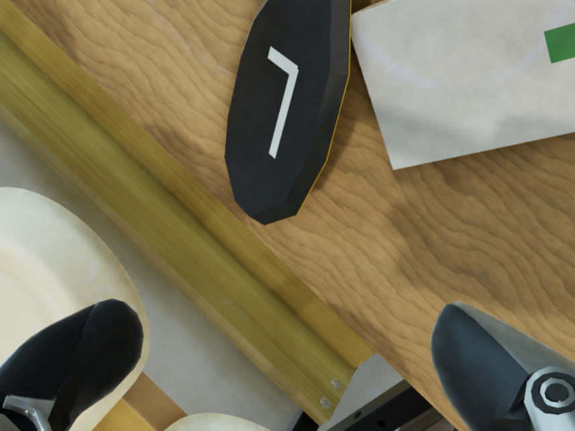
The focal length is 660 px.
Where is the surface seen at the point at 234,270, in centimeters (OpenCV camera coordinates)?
(-5.5, 5.8, 68.6)

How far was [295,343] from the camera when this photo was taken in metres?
0.67

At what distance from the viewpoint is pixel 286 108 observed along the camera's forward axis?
0.25 m

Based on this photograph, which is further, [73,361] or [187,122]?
[187,122]

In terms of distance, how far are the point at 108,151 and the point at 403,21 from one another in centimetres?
52.3

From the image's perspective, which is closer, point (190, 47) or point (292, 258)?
point (190, 47)

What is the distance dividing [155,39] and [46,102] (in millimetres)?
432

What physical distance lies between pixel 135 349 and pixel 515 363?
0.05 m

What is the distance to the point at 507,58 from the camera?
0.673 feet

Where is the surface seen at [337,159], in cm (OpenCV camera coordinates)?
(2.1, -2.4, 27.8)

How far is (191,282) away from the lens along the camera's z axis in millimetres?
640

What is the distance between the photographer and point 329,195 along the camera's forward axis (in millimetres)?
287

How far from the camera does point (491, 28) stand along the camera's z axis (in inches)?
8.01

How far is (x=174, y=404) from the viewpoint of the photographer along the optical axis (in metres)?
0.27

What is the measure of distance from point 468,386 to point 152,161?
63.0 cm

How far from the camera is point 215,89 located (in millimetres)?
288

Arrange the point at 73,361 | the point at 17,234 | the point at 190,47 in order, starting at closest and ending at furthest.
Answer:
the point at 73,361 < the point at 17,234 < the point at 190,47
